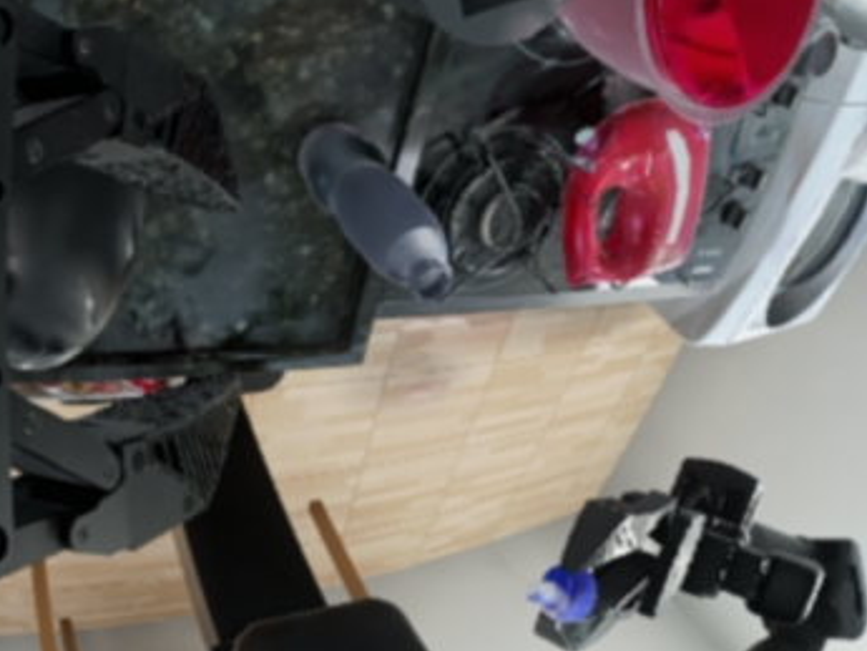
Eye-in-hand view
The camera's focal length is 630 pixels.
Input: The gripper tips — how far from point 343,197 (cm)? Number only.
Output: 24.0
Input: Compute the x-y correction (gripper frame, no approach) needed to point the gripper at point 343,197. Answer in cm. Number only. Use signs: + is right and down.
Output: -2.6, -6.7
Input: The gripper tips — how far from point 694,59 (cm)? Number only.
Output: 41.1
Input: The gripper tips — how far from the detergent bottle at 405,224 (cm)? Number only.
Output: 20.0
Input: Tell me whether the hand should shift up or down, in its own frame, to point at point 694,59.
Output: up
